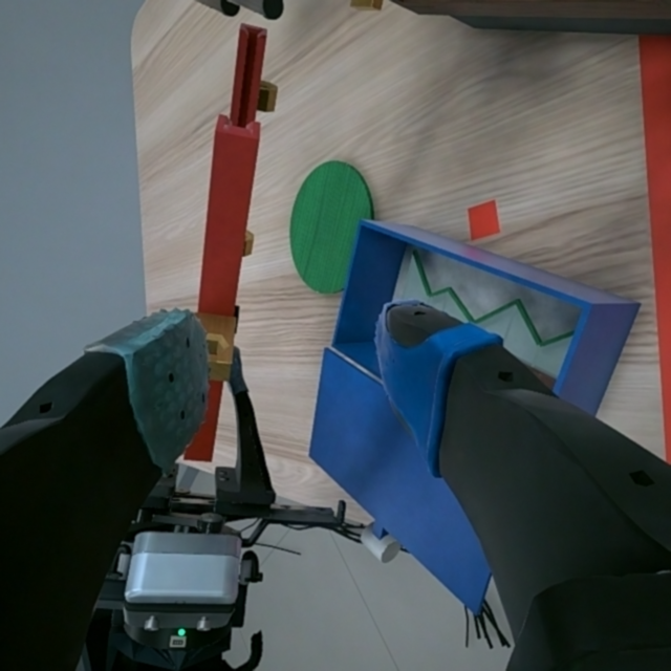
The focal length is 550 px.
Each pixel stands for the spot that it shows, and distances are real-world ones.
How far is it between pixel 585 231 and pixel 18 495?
0.28 meters

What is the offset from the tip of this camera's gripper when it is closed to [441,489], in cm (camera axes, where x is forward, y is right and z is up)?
(17.4, 6.6, -8.7)

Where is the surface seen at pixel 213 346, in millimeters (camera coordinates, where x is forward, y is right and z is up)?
(194, -43, -4)

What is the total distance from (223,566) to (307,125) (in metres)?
0.36

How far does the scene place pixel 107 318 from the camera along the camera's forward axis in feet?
4.79

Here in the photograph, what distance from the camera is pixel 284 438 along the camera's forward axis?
0.51 meters

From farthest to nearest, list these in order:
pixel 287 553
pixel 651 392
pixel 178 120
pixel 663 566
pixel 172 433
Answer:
pixel 287 553
pixel 178 120
pixel 651 392
pixel 172 433
pixel 663 566

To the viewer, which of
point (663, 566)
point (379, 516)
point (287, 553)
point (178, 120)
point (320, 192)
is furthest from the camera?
point (287, 553)

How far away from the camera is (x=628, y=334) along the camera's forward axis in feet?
0.87

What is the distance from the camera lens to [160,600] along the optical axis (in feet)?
0.68

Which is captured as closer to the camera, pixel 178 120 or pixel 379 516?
pixel 379 516

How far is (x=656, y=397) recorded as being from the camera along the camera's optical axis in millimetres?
258

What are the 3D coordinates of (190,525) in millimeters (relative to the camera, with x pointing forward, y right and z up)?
(277, -73, -95)

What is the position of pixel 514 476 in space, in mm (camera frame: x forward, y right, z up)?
(74, 24, -19)

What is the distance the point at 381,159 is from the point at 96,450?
347 millimetres

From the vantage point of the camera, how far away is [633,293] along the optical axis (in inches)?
10.38

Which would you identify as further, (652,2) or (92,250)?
(92,250)

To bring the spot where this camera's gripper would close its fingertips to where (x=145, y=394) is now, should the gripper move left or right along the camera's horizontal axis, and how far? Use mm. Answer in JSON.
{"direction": "left", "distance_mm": 23}

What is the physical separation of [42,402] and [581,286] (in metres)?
0.25

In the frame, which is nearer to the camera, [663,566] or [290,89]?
[663,566]

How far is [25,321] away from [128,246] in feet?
1.03

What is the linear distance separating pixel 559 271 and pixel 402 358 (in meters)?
0.22

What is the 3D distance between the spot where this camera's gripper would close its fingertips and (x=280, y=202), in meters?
0.39

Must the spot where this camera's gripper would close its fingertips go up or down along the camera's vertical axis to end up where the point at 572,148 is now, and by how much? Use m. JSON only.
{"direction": "up", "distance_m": 0.091}

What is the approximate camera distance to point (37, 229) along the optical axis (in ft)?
3.86

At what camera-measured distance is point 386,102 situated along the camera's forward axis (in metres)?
0.39

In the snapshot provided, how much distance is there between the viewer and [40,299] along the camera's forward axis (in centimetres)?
131.6
